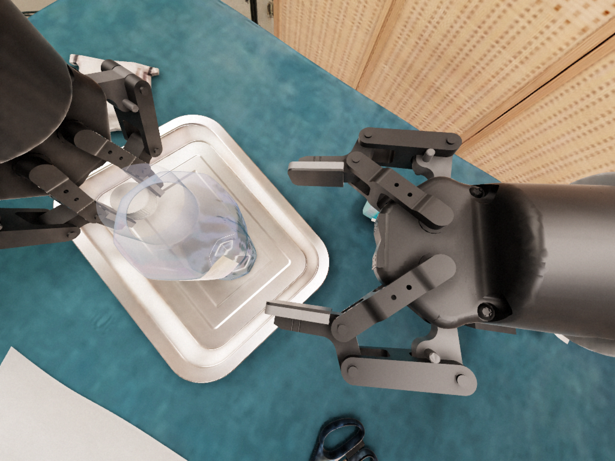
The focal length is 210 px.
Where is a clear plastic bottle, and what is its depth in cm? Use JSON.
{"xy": [196, 219], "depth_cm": 8.9}
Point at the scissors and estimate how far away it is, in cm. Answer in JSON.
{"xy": [342, 450], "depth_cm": 21.4}
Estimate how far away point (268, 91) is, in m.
0.30
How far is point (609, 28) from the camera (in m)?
0.48
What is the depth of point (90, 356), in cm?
20.6
